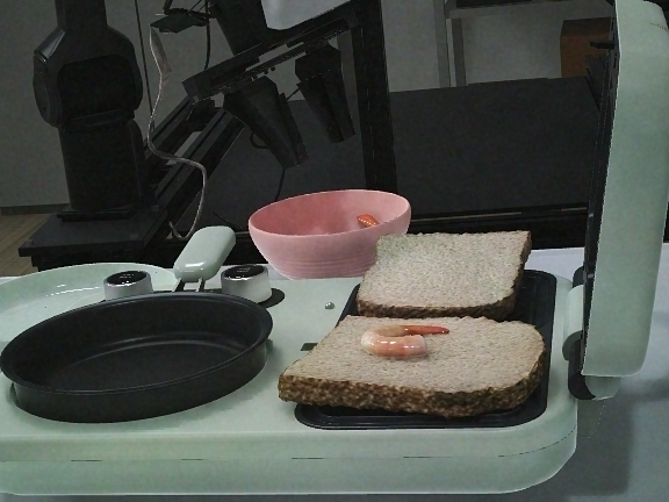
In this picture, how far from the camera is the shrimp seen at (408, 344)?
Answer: 30.0 inches
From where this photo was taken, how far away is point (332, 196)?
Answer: 46.9 inches
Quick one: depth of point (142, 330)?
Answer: 35.9 inches
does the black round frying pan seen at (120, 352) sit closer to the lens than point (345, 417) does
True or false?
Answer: false
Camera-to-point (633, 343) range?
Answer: 27.0 inches
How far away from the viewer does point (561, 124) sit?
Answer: 68.7 inches
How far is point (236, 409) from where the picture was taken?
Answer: 30.2 inches
